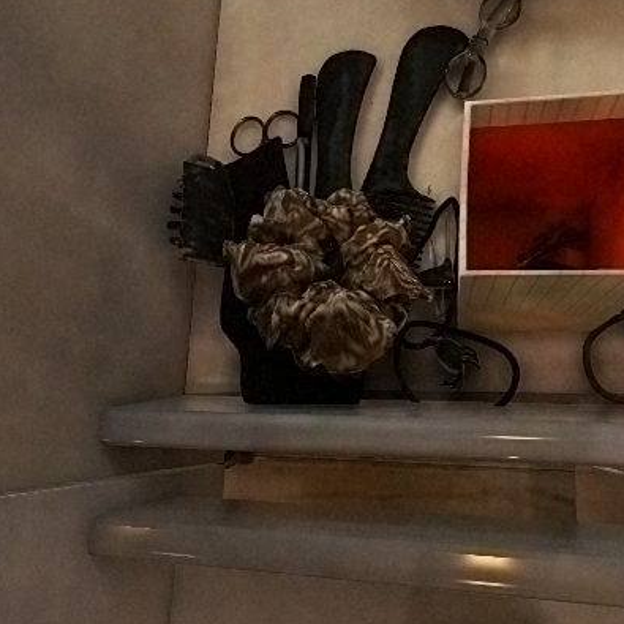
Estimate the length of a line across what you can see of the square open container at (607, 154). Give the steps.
Real size ≈ 10.6 cm
Edge pixels: (563, 94), (563, 331)
Apparent size = 331 - 94 = 237 px
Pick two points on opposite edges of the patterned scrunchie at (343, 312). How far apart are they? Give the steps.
Real size ≈ 8.9 cm
Edge pixels: (259, 214), (397, 333)
Apparent size = sqrt((397 - 259)^2 + (333 - 214)^2) = 182 px
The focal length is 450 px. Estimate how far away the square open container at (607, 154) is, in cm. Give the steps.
Distance = focal length * real size / apparent size = 450 * 10.6 / 237 = 20.1 cm
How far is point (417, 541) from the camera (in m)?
0.178
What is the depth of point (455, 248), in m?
0.258
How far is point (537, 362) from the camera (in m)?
0.243
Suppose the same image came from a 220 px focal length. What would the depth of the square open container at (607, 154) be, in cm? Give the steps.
Distance = focal length * real size / apparent size = 220 * 10.6 / 237 = 9.8 cm
